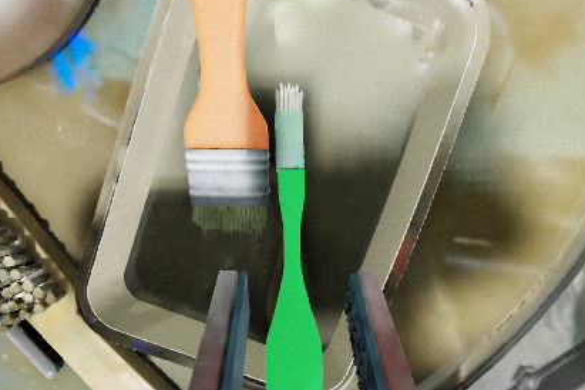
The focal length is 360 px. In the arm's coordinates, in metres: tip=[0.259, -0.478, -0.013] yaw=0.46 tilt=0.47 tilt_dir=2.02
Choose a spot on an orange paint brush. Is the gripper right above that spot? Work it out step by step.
Orange paint brush: pixel (218, 155)
Spot straight below the gripper: (294, 273)
Gap right in the picture ≈ -0.032 m
Gap up in the picture ≈ 0.048 m
Picture right, in the arm's axes = (cos(yaw), sin(yaw)) = (cos(0.46), sin(0.46)) = (0.896, 0.444)
Picture up, in the arm's axes = (-sin(yaw), cos(yaw)) = (-0.444, 0.896)
Move = gap right × picture right + gap up × picture up = -0.032 × (0.896, 0.444) + 0.048 × (-0.444, 0.896) = (-0.050, 0.029) m
Target = tip + move = (0.259, -0.478) + (-0.050, 0.029) = (0.209, -0.449) m
Length of the move = √((-0.050)² + 0.029²) = 0.058 m
Lined up (within 0.02 m)? 0.058 ≥ 0.02, so no
